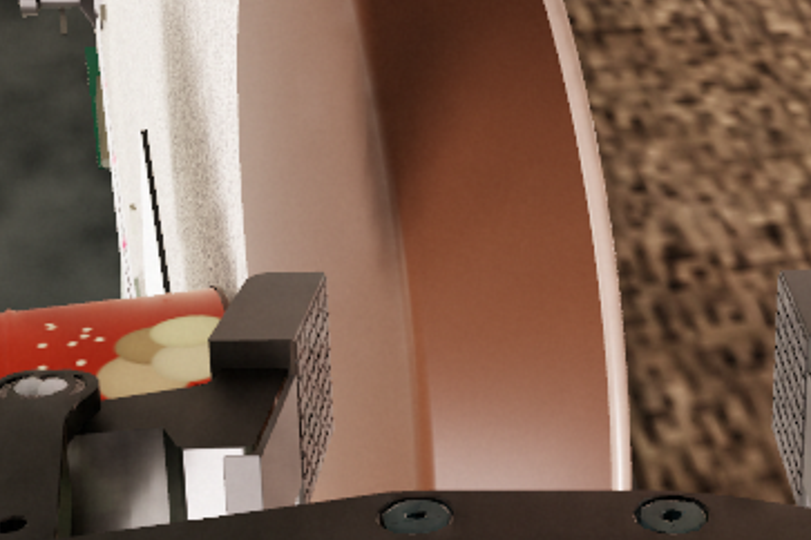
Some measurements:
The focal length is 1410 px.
Operator: Horizontal and vertical move so the jaws point at the point at [329, 12] in centimeters? A rough figure will do.
Robot: Left 3 cm, up 3 cm.
Operator: tcp to the point at [329, 12] along the approach axis, how far
Report lengths in centimeters. A rough figure will do.
Robot: 4 cm.
